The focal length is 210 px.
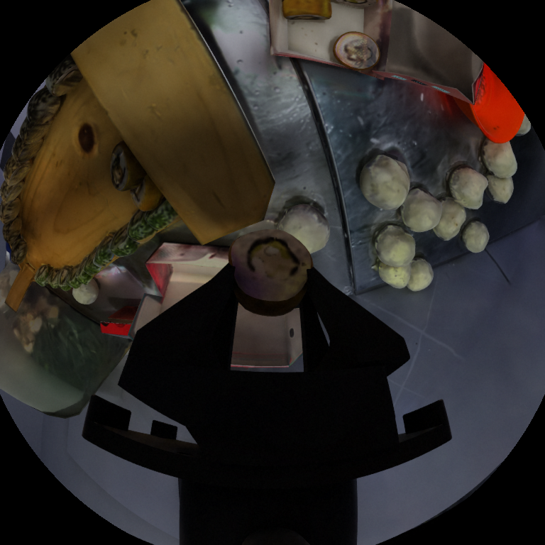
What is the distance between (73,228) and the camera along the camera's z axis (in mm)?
181

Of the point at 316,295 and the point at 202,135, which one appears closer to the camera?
the point at 316,295

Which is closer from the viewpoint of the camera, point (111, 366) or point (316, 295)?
point (316, 295)

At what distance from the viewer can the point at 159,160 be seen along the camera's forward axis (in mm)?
122

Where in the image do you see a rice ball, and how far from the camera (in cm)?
[379, 173], 18.9 cm

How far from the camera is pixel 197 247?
0.29 metres

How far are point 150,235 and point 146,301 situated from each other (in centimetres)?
15.1

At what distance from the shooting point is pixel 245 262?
10.1 centimetres

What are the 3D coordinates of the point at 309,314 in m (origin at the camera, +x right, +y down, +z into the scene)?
(0.020, 0.022, 0.106)

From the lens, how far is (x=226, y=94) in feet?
0.31

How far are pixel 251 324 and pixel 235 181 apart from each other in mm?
246

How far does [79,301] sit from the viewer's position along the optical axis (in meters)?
0.31

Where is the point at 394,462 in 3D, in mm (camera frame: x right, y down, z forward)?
(28, 43, 26)

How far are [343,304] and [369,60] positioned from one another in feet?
0.71

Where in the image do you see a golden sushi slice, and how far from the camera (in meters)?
[261,287], 0.095 meters

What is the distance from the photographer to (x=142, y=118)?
0.310 feet

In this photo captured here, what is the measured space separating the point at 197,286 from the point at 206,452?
13.35 inches

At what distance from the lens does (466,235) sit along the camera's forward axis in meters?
0.28

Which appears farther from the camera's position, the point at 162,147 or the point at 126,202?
the point at 126,202
